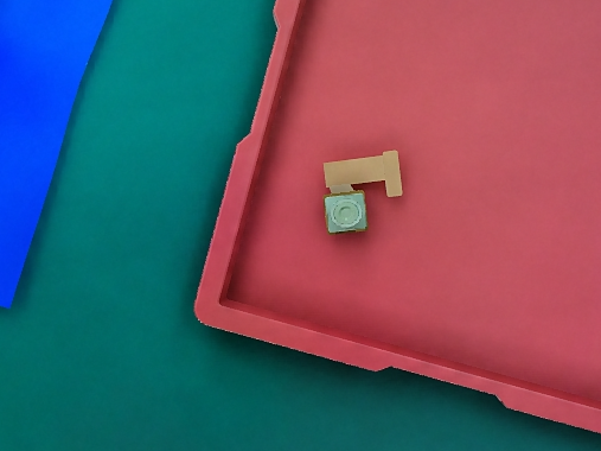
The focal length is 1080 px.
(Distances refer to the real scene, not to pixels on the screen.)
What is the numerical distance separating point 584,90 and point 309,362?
0.077m

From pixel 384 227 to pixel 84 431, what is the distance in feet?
0.246

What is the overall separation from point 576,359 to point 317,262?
5.5 cm

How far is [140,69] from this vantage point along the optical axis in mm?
219

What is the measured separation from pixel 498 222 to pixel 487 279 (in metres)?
0.011

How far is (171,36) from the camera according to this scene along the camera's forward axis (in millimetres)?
219

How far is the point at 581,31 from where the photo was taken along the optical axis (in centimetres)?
21.5

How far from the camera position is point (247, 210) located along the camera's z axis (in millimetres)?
214

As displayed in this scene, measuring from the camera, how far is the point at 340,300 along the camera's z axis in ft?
0.709

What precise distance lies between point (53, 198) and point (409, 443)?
8.9cm

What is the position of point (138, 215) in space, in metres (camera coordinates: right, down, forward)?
(-0.033, -0.002, 0.220)

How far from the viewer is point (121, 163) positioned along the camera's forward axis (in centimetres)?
22.0

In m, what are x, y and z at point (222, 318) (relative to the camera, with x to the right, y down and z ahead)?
(-0.015, 0.018, 0.211)

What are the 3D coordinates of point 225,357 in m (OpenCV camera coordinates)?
(-0.015, 0.027, 0.222)

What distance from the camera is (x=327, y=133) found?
0.705ft

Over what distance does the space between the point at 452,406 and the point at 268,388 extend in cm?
3.8

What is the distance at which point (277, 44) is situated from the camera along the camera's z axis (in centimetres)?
20.9

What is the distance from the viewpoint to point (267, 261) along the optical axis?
21.6 centimetres
